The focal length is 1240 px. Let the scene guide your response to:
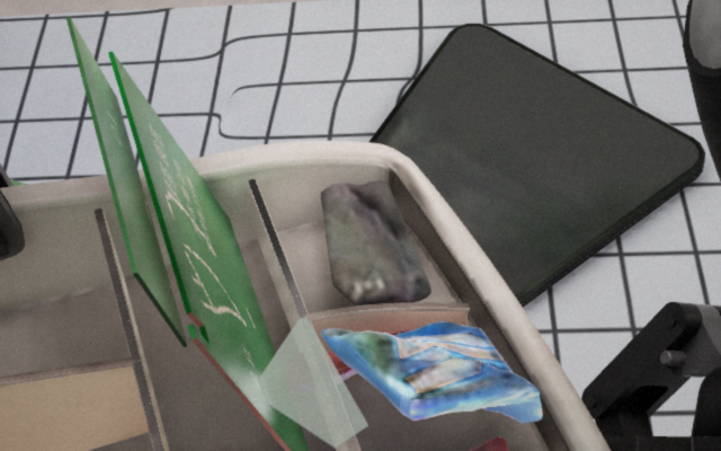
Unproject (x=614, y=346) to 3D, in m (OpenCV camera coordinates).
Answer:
(0.119, 0.057, 0.581)

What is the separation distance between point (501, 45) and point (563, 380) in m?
0.425

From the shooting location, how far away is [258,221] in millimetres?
354

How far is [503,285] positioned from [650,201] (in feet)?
1.012

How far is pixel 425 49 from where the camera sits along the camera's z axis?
0.736m

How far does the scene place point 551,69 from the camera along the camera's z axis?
69.8 cm

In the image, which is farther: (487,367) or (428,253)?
(428,253)

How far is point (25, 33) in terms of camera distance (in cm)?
76.8

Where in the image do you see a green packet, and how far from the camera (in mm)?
(192, 215), 308 mm

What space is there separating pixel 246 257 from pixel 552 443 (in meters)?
0.110

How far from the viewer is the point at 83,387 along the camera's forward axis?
12.07 inches

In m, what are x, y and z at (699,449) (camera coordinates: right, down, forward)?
(0.105, 0.069, 0.384)

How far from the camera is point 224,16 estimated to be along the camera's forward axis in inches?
30.24

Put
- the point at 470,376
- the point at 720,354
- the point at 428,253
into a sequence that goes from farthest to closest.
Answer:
the point at 720,354, the point at 428,253, the point at 470,376

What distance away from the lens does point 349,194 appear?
14.37 inches

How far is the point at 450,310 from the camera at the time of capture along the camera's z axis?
336 millimetres

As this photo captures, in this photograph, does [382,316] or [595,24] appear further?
[595,24]
